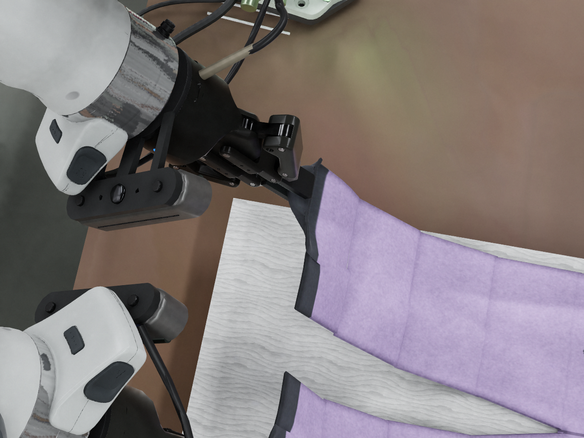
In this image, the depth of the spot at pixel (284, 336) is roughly 107.9 centimetres.
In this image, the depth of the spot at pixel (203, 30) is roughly 129.4 centimetres.
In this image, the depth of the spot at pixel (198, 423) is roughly 105.0 centimetres.
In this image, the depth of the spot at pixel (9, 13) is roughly 70.2 centimetres.
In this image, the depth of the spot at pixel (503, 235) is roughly 121.0 centimetres.
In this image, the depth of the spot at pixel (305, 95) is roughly 126.6 centimetres.
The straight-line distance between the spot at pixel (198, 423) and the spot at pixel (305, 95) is 40.2 centimetres.
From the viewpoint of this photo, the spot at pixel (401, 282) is 105.0 centimetres away.
